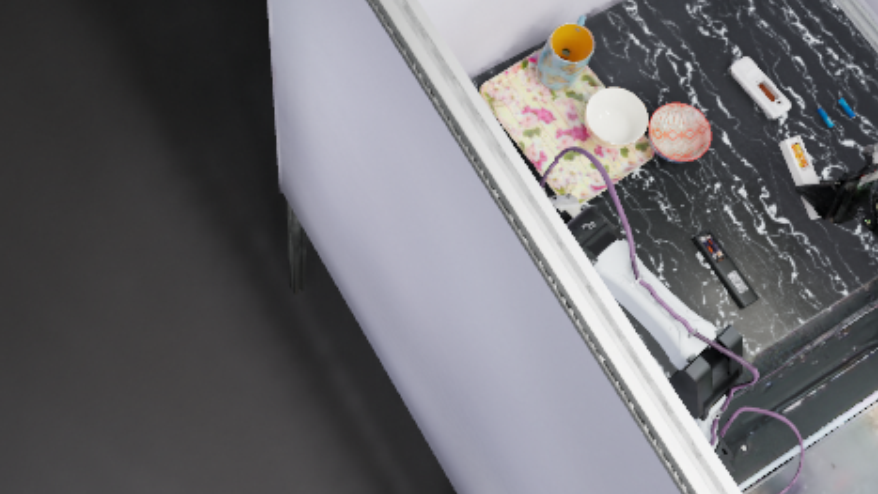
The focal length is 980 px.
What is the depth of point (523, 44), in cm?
192.4
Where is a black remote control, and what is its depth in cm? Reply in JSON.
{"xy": [736, 292], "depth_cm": 174.8}
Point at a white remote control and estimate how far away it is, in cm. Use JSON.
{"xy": [747, 74], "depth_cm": 188.9}
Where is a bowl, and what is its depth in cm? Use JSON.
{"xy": [617, 106], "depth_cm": 184.4}
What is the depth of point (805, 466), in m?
1.67
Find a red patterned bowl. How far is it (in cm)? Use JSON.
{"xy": [683, 138], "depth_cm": 184.7}
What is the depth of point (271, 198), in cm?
257.7
